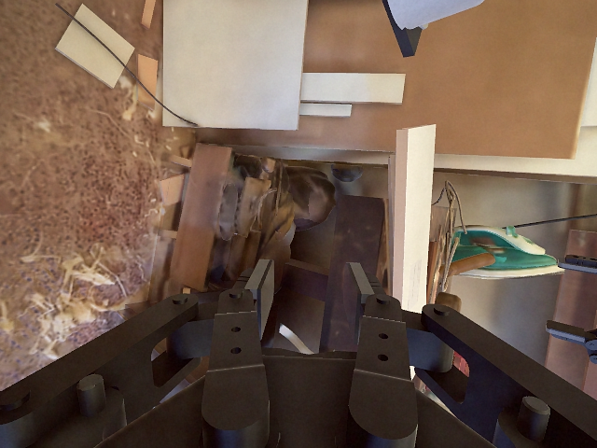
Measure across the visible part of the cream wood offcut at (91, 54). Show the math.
Real span ≈ 8.5 cm
Edges: (82, 68), (100, 43)
Apparent span = sqrt((100 - 82)^2 + (68 - 43)^2) = 31 px
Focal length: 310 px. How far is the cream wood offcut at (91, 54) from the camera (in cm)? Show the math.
Distance = focal length * real span / apparent span = 310 * 8.5 / 31 = 85.0 cm
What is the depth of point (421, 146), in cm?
42.3
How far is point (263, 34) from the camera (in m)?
0.88
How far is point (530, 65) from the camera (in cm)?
71.8
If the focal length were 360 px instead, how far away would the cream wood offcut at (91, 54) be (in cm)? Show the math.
Distance = focal length * real span / apparent span = 360 * 8.5 / 31 = 98.7 cm
